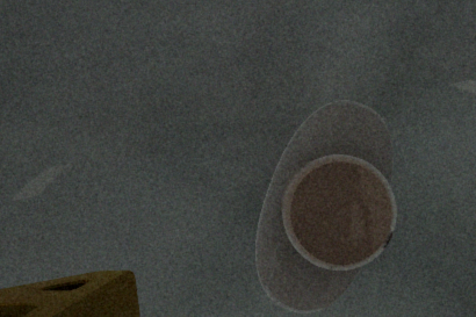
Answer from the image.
What's the offset between my fingertips and pixel (382, 136), per axis of my own frame?
(a) right: 2 cm; up: 1 cm; forward: 7 cm
(b) left: 2 cm; up: 1 cm; forward: 7 cm
-> (a) right: 2 cm; up: 1 cm; forward: 7 cm
How should I move, left or right, to get my gripper in line with pixel (282, 268)?
(a) left
(b) right
-> (a) left
how far do I still have to push forward to be even with pixel (282, 268)
(a) 3 cm
(b) 5 cm
-> (b) 5 cm
